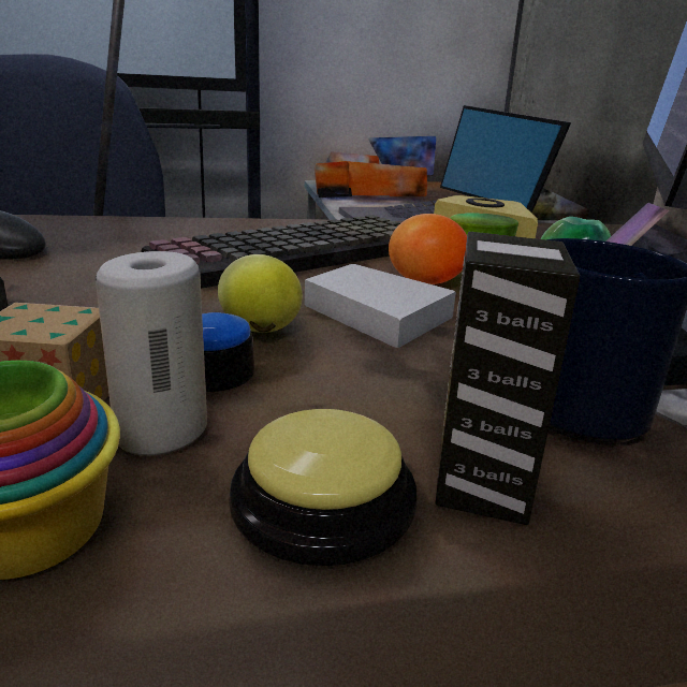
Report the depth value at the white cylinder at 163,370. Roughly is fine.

0.31 m

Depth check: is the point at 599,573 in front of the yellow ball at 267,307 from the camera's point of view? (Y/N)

Y

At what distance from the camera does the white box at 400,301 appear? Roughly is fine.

0.49 m

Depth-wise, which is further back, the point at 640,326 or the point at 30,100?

the point at 30,100

